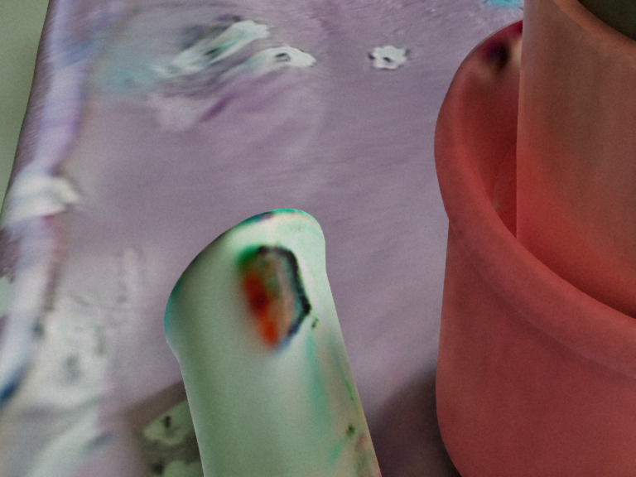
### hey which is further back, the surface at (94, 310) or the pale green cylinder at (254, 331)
surface at (94, 310)

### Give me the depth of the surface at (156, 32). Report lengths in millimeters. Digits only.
368

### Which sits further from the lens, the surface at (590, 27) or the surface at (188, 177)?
surface at (188, 177)

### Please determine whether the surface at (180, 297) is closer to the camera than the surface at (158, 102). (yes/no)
Yes.

